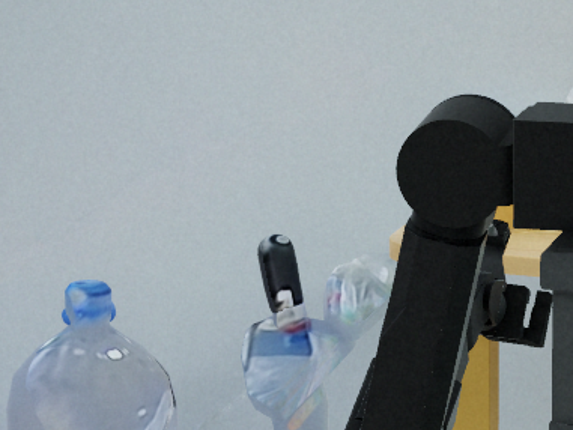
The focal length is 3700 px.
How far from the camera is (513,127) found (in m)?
3.866

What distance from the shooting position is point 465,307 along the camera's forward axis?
397.3 cm

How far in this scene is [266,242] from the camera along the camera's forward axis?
5.457m

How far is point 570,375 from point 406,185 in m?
0.282

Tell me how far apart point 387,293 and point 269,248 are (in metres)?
0.185

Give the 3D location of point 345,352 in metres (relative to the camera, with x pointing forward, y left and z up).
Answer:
(5.445, -0.086, -0.203)

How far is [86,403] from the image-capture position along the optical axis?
5.545m

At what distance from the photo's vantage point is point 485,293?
14.095ft

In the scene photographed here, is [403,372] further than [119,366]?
No

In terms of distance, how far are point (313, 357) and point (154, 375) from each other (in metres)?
0.307

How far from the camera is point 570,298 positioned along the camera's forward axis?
3.794 meters

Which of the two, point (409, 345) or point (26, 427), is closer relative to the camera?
point (409, 345)

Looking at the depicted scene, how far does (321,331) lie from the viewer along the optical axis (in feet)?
17.849

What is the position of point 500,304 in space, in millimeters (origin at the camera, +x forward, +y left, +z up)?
(4363, -252, -106)

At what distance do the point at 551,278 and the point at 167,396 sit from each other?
1.900m

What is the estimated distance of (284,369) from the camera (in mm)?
5423

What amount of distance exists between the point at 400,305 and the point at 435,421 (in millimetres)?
140

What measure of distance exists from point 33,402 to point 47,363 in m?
0.064

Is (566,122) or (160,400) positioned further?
(160,400)

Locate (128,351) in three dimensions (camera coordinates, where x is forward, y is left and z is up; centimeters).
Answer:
(560.7, 23.9, -20.6)

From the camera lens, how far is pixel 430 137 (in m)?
3.903
